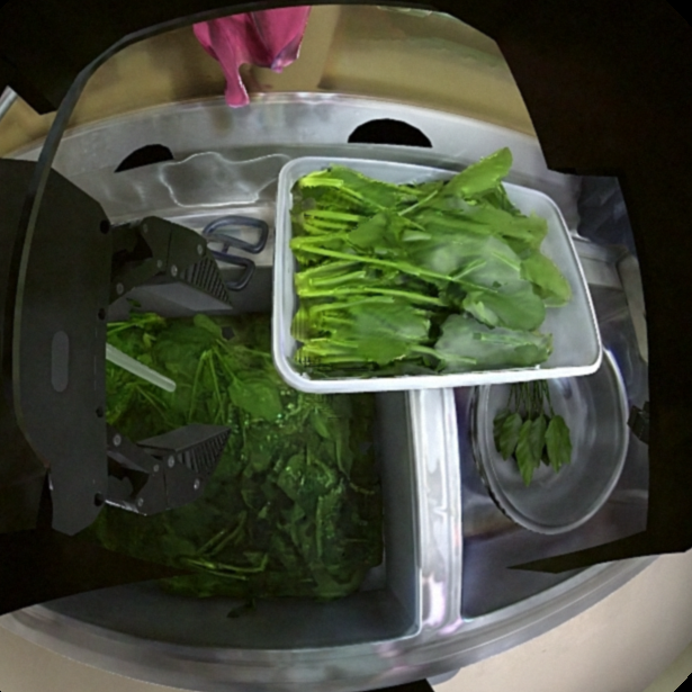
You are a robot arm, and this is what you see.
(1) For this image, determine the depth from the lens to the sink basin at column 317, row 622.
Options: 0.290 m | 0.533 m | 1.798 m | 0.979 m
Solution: 0.290 m
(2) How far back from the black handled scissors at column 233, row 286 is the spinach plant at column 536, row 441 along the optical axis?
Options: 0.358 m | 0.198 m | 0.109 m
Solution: 0.198 m
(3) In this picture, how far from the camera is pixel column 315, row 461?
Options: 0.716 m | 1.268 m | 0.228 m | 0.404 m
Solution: 0.404 m
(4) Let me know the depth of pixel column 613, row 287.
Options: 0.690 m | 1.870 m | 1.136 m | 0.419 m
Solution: 0.419 m
